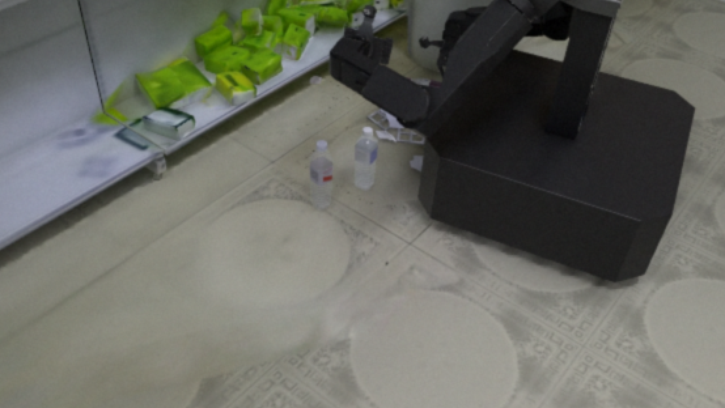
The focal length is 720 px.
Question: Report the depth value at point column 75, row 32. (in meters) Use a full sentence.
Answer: The distance from the camera to point column 75, row 32 is 1.9 m.

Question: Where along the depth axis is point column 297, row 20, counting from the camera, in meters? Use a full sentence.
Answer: From the viewpoint of this photo, point column 297, row 20 is 2.4 m away.

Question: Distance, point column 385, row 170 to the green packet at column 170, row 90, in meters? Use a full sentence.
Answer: The 3D distance between point column 385, row 170 and the green packet at column 170, row 90 comes to 0.7 m.

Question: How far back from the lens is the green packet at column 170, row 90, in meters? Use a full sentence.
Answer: The green packet at column 170, row 90 sits 2.1 m from the camera.

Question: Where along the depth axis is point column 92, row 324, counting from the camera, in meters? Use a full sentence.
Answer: Point column 92, row 324 sits 1.7 m from the camera.

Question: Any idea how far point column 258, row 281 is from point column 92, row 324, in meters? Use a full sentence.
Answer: The direct distance between point column 258, row 281 and point column 92, row 324 works out to 0.4 m.

